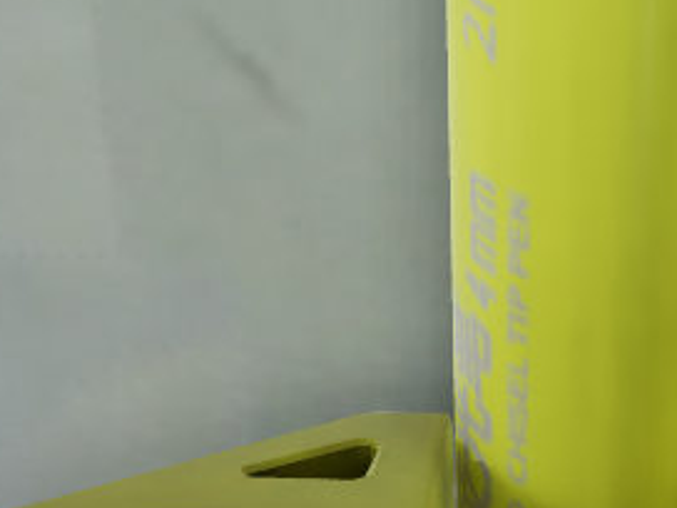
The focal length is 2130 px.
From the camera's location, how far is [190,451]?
0.138 meters

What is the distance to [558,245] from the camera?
3.88 inches

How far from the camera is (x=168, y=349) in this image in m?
0.134

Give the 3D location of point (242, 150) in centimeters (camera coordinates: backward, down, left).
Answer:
(-12.5, -0.6, 0.6)

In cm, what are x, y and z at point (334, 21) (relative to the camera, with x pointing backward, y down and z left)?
(-12.0, -1.3, 0.0)

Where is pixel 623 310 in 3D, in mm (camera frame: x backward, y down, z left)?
(-100, 3, -13)

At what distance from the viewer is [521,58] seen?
9.4cm

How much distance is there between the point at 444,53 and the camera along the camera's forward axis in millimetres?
121

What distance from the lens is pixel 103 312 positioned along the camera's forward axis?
5.21 inches

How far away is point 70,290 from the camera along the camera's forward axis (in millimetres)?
132

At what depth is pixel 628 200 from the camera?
96mm

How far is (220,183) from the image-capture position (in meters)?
0.127
